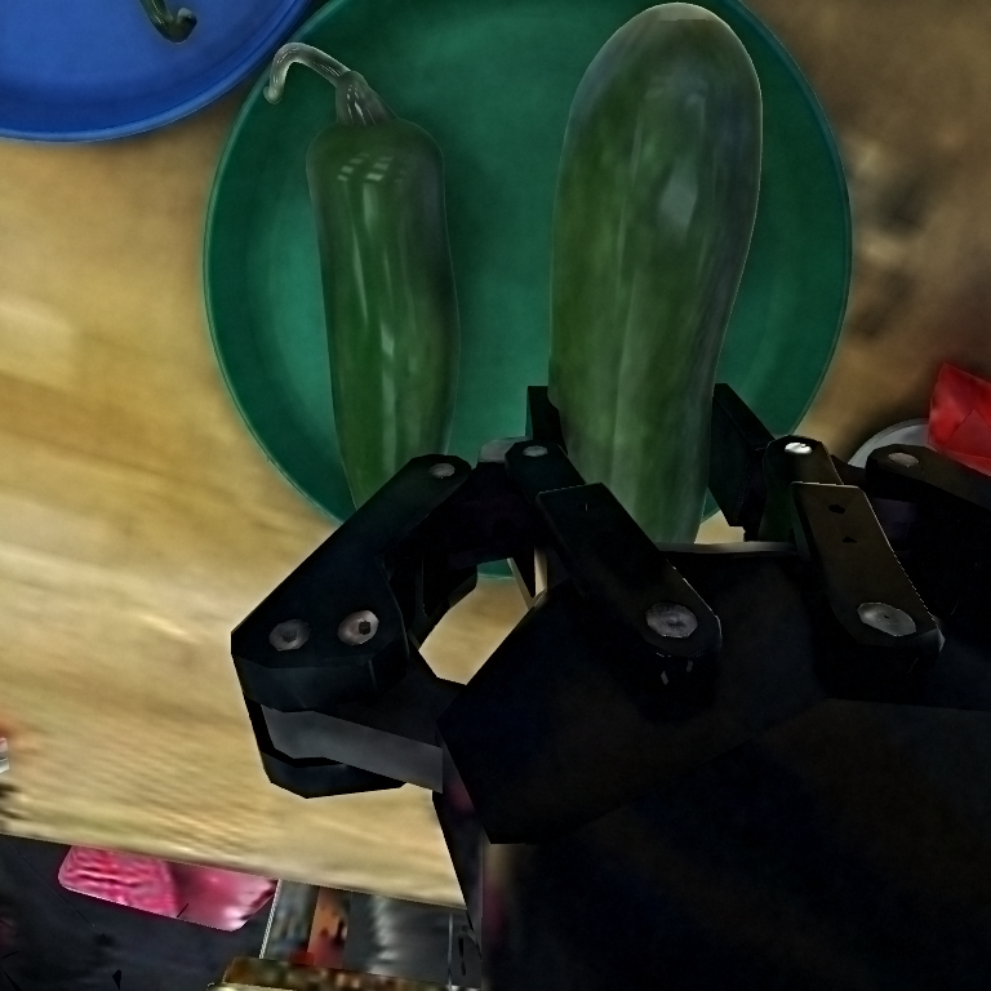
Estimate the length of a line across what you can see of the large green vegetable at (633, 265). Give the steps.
True size ~ 3.9 cm
Edges: (551, 251), (739, 284)
Apparent size = sqrt((739 - 551)**2 + (284 - 251)**2) = 191 px
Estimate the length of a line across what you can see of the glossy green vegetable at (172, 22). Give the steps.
True size ~ 1.2 cm
Edges: (142, 7), (192, 32)
Apparent size = sqrt((192 - 142)**2 + (32 - 7)**2) = 56 px
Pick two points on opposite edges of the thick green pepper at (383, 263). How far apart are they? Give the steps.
True size ~ 3.5 cm
Edges: (321, 277), (450, 250)
Apparent size = sqrt((450 - 321)**2 + (277 - 250)**2) = 132 px
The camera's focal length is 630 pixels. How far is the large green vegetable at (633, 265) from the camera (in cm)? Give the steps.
Distance from the camera = focal length * true size / apparent size = 630 * 3.9 / 191 = 12.9 cm
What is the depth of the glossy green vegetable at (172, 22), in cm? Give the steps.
Distance from the camera = focal length * true size / apparent size = 630 * 1.2 / 56 = 13.5 cm
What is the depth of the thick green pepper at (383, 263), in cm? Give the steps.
Distance from the camera = focal length * true size / apparent size = 630 * 3.5 / 132 = 16.7 cm
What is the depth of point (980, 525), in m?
0.11
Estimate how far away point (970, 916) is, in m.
0.03
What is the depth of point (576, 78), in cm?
16.5
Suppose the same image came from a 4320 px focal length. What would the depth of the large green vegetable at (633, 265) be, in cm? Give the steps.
Distance from the camera = focal length * true size / apparent size = 4320 * 3.9 / 191 = 88.2 cm
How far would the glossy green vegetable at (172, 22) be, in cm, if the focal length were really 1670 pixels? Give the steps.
Distance from the camera = focal length * true size / apparent size = 1670 * 1.2 / 56 = 35.8 cm
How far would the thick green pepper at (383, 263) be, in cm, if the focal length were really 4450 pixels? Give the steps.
Distance from the camera = focal length * true size / apparent size = 4450 * 3.5 / 132 = 118.0 cm
